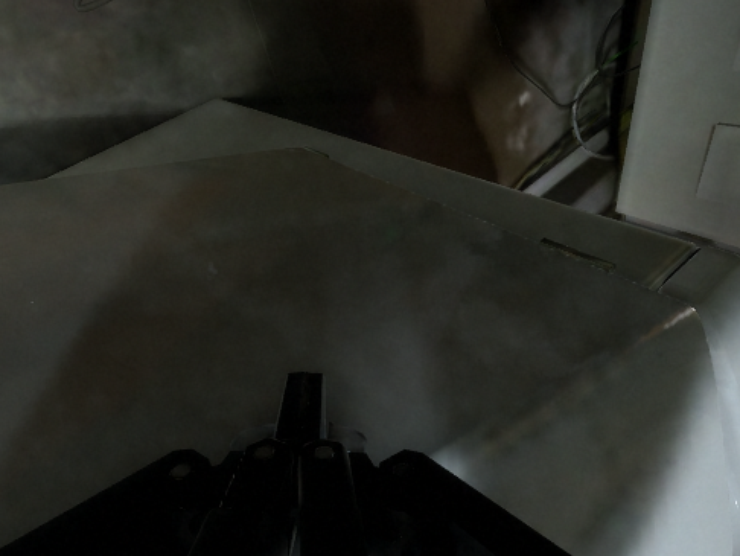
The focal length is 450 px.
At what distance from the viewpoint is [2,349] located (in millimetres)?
180

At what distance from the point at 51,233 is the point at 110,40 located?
592 mm

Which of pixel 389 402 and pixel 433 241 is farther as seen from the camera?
pixel 433 241

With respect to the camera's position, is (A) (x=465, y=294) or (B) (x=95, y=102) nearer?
(A) (x=465, y=294)

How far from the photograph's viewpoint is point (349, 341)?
197 millimetres

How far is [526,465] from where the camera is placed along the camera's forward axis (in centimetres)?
16.2

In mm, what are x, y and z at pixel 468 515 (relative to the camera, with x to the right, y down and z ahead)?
(19, 47, 92)

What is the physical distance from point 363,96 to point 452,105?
298 mm

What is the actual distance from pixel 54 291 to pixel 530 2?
1.382 metres

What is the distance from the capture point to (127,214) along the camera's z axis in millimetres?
315

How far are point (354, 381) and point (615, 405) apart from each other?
0.355ft

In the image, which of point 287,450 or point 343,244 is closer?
point 287,450

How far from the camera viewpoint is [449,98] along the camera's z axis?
1.194m

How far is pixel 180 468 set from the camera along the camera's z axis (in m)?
0.100

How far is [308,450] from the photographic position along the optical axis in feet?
0.359

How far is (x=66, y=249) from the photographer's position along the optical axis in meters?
0.263

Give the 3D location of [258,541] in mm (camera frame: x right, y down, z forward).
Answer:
(-20, 47, 81)

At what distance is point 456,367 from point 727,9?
56.18 inches

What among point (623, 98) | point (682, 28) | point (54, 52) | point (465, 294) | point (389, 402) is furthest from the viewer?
point (623, 98)

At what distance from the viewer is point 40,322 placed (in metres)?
0.198

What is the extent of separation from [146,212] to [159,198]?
0.030 metres

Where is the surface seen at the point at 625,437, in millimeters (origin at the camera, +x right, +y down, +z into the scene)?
(103, 65, 194)

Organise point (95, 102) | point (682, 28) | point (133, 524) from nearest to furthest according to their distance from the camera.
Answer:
1. point (133, 524)
2. point (95, 102)
3. point (682, 28)
